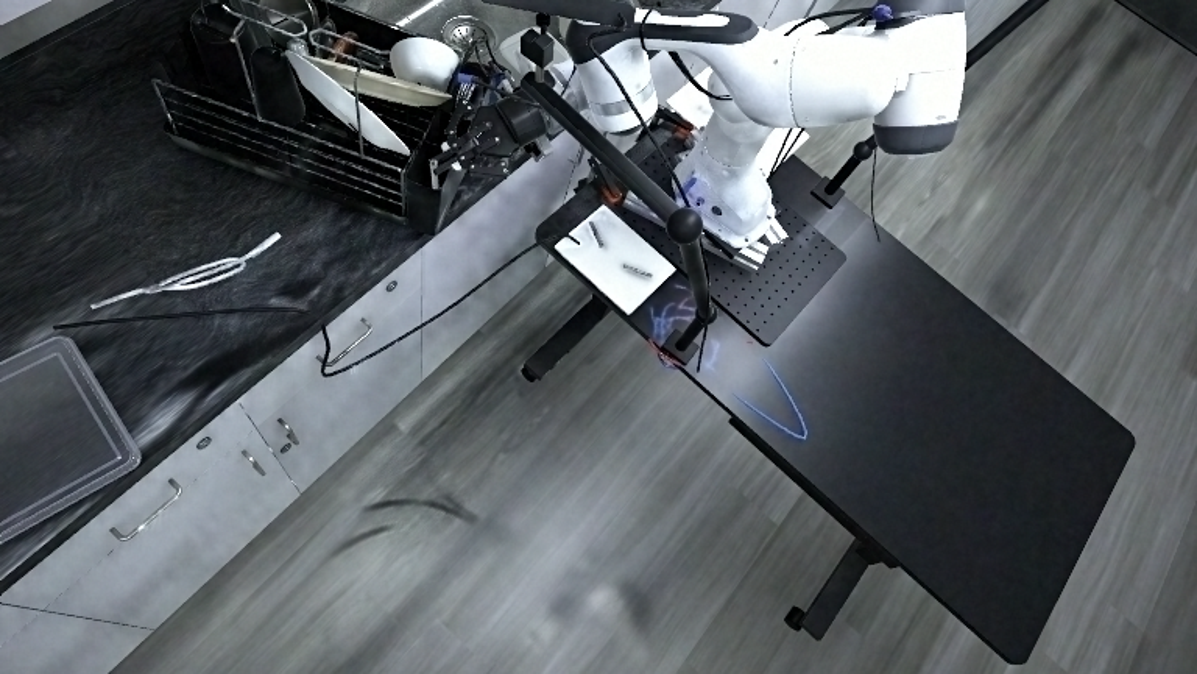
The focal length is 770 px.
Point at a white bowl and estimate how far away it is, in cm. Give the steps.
Position in the image: (434, 67)
Edge pixels: (416, 84), (429, 39)
Apparent span = sqrt((429 - 416)**2 + (84 - 39)**2) = 47 px
Actual span ~ 7.6 cm
Depth = focal length * actual span / apparent span = 770 * 7.6 / 47 = 124.5 cm
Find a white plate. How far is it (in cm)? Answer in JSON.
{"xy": [329, 88], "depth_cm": 106.7}
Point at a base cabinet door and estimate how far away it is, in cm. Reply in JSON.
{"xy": [223, 490], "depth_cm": 142.6}
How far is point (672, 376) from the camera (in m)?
2.29
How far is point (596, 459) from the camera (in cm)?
214.1
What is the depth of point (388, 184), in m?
1.34
